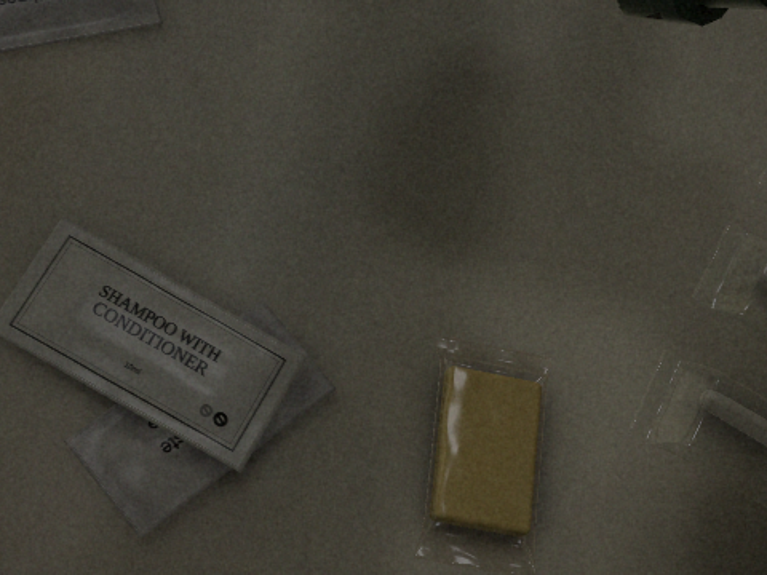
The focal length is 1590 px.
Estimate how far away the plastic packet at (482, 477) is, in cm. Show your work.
Real span: about 7.7 cm
Endpoints: (474, 568), (496, 346)
Span in the image = sqrt((496 - 474)^2 + (568 - 346)^2) = 223 px
Depth = focal length * real span / span in the image = 1590 * 7.7 / 223 = 54.9 cm
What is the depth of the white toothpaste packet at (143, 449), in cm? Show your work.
Real span: about 3.9 cm
Endpoints: (110, 407), (185, 503)
Span in the image = sqrt((185 - 110)^2 + (503 - 407)^2) = 122 px
Depth = focal length * real span / span in the image = 1590 * 3.9 / 122 = 50.8 cm
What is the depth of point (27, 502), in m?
0.496
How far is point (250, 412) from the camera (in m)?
0.514
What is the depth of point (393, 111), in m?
0.571
